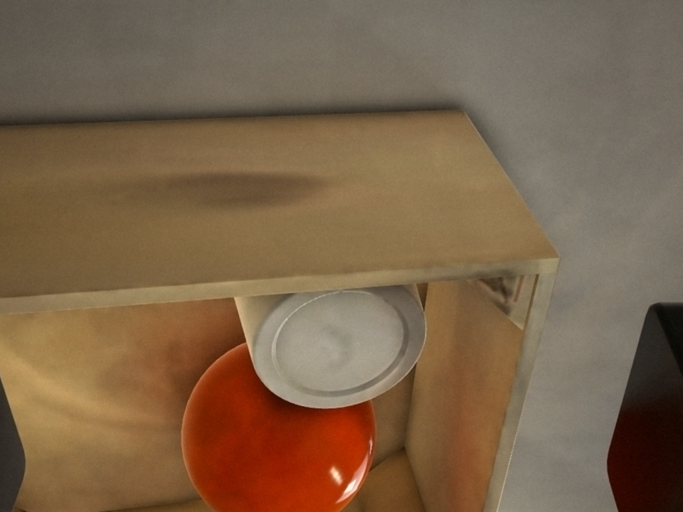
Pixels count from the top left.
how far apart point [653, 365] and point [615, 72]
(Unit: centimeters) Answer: approx 16.1 centimeters
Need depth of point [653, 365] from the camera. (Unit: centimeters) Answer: The depth is 7.3 centimeters.
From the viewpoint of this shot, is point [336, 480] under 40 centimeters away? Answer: Yes
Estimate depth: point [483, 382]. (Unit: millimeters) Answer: That's 202 millimeters.
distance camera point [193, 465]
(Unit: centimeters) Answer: About 21.4 centimeters from the camera.
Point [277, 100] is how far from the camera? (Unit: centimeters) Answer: 20.6 centimeters.
